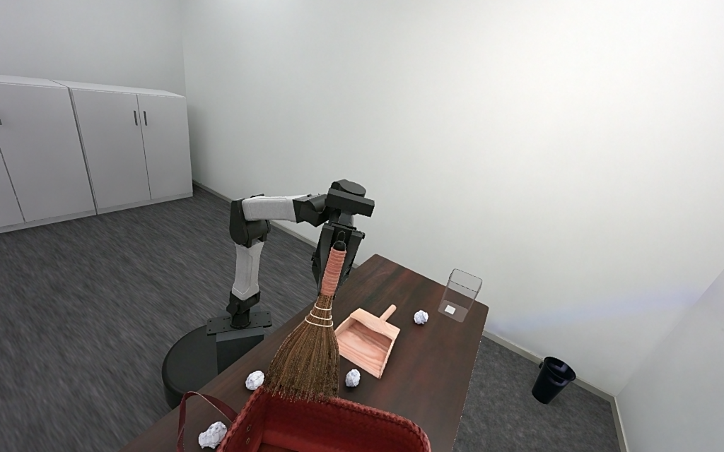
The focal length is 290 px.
Q: What distance is the white crumpled paper ball at pixel <209, 437> from the camera at? In cm, please.
A: Around 63 cm.
Q: If I'm looking through this camera, how far away is the clear plastic bin at pixel <461, 297>? In cm, please.
A: Maybe 113 cm.
Q: As seen in the photo, which lies farther from the camera: the broom at pixel <307, 369> or the light wooden dustpan at pixel <367, 352>?
A: The light wooden dustpan is further.
Q: Checking: how far is the point at <617, 175> from my camera right now? In cm, please.
A: 154 cm from the camera.
Q: From the camera, how far is the point at <502, 27>? In cm, please.
A: I'd say 163 cm.
Q: Length of the straight line joining the point at <210, 287> and the clear plastic bin at pixel <461, 297>? In cm, please.
A: approx 181 cm
